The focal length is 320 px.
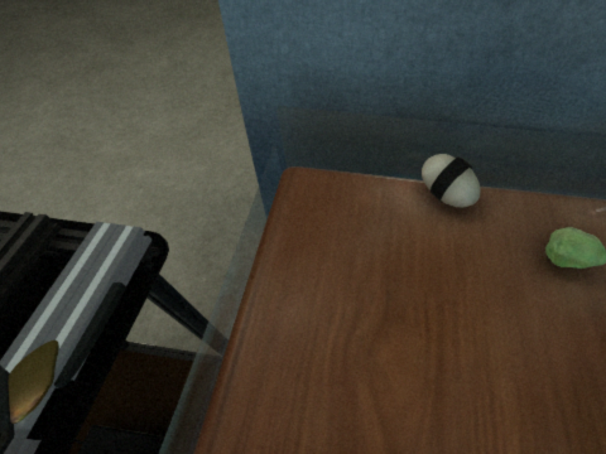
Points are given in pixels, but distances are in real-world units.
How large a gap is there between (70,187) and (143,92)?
1.897ft

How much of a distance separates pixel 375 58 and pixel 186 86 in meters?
1.52

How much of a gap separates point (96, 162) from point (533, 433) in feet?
4.98

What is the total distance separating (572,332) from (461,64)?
23.7cm

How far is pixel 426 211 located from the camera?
276mm

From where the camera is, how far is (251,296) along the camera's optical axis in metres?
0.25

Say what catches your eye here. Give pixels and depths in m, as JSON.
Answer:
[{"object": "white toy sushi", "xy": [455, 186], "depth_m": 0.249}]

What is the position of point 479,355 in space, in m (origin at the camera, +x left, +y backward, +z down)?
(-0.120, -0.206, 0.087)

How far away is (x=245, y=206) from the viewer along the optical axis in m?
1.15

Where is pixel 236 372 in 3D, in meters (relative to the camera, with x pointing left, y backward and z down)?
(0.042, -0.217, 0.096)

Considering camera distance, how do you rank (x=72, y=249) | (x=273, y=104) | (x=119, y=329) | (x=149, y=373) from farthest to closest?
1. (x=149, y=373)
2. (x=273, y=104)
3. (x=72, y=249)
4. (x=119, y=329)

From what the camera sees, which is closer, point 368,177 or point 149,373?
point 368,177

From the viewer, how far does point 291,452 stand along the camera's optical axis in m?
0.19

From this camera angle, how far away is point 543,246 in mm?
246

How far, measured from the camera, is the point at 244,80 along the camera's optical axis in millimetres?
328

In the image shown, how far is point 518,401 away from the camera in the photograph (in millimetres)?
189

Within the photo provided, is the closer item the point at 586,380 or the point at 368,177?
the point at 586,380

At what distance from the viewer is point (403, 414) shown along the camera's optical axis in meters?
0.19
